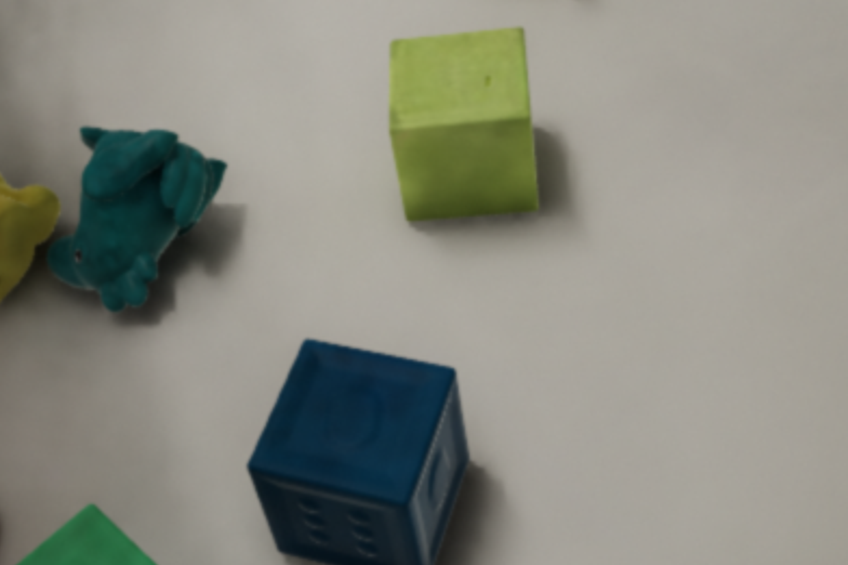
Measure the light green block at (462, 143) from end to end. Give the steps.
Real span: about 7.4 cm
Edge pixels: (453, 34), (468, 216)
Apparent span = sqrt((468 - 453)^2 + (216 - 34)^2) = 183 px
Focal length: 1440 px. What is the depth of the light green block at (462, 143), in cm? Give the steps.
Distance from the camera = focal length * real span / apparent span = 1440 * 7.4 / 183 = 58.2 cm
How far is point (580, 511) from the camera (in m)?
0.488
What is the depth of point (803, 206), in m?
0.563
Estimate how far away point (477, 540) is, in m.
0.487
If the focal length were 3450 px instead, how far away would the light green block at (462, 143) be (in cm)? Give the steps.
Distance from the camera = focal length * real span / apparent span = 3450 * 7.4 / 183 = 139.5 cm
